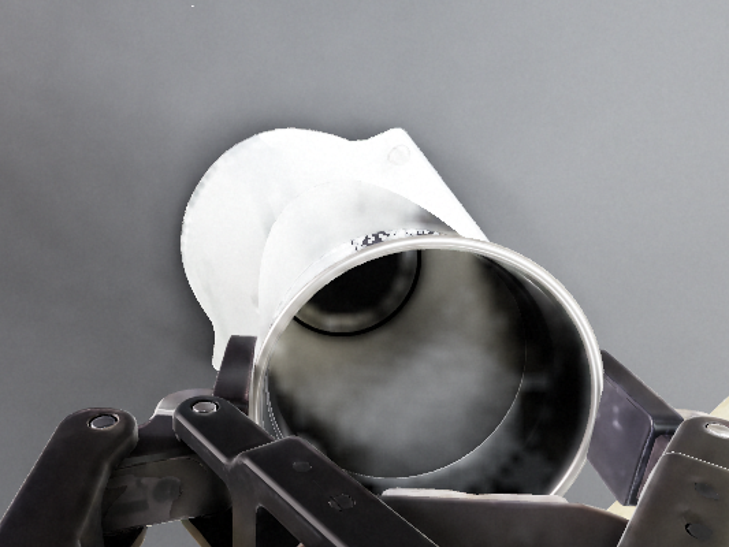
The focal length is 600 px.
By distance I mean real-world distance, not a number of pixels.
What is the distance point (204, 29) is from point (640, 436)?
0.34 m

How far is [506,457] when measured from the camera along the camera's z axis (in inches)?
6.73

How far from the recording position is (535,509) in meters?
0.09

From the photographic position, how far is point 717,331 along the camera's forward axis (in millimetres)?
457

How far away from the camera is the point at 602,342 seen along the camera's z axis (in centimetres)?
44.6

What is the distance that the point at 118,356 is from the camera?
0.39m

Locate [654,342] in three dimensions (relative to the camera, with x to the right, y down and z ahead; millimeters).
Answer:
(196, 53, 451)

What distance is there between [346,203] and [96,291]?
237mm

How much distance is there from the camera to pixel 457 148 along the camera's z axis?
16.10 inches

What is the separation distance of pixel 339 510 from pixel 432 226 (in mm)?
115

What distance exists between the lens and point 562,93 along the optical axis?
41.4 cm

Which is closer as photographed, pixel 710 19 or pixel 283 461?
pixel 283 461

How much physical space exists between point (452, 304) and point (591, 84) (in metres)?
0.20

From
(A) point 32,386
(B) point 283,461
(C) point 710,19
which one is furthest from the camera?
(C) point 710,19

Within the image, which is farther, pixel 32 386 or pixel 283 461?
pixel 32 386

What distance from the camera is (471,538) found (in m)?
0.08

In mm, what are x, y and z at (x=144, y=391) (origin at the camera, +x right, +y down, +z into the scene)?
(-158, 85, 400)

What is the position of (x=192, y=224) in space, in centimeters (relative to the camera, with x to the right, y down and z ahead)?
(-10.9, -2.9, 36.8)

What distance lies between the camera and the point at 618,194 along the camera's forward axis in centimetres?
43.0

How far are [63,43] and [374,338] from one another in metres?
0.26

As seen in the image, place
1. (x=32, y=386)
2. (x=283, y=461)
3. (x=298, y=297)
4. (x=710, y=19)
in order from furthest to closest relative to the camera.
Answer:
(x=710, y=19), (x=32, y=386), (x=298, y=297), (x=283, y=461)

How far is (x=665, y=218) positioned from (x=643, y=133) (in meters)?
0.06
